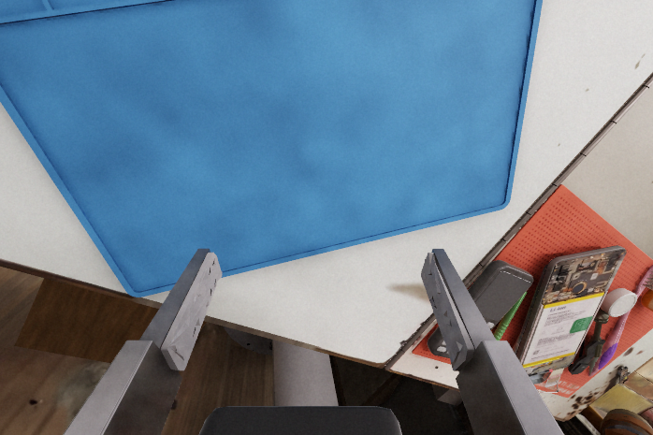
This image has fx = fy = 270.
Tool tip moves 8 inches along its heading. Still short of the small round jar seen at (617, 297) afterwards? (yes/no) No.
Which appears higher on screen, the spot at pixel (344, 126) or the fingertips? The spot at pixel (344, 126).
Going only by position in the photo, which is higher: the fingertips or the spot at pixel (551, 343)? The fingertips.
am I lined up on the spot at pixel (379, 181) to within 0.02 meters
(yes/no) No.
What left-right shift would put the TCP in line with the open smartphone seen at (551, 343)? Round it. 23 centimeters to the right.
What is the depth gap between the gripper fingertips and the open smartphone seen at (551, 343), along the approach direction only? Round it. 6 centimeters.
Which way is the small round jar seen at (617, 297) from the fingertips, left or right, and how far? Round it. 30 centimeters to the right.
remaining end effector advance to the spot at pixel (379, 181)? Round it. 8 centimeters.
